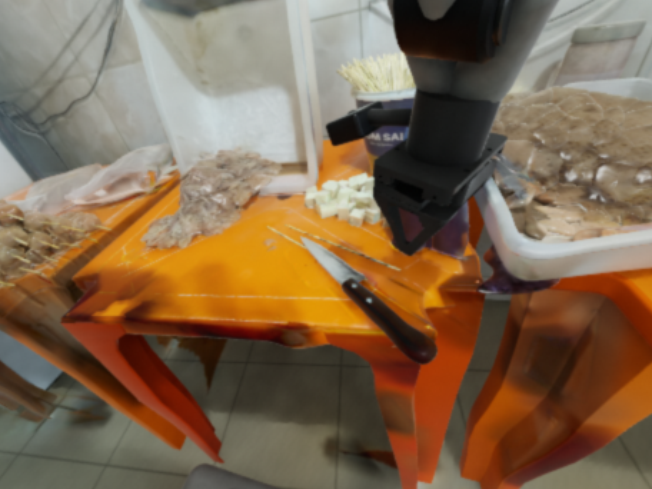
lens-to-spot at pixel (252, 280) distance (m): 0.43
shallower of the kitchen knife at pixel (355, 292) and the spot at pixel (382, 80): kitchen knife at pixel (355, 292)
Distance (the kitchen knife at pixel (355, 292), the spot at pixel (252, 280)) (m): 0.17
range the spot at pixel (415, 293) to the spot at pixel (432, 421) (m): 0.36
depth of the spot at pixel (82, 75) (m): 0.96
distance camera to the spot at pixel (432, 421) (m): 0.58
the spot at pixel (415, 293) z-depth (m): 0.38
depth reading for the spot at pixel (621, 270) (m): 0.36
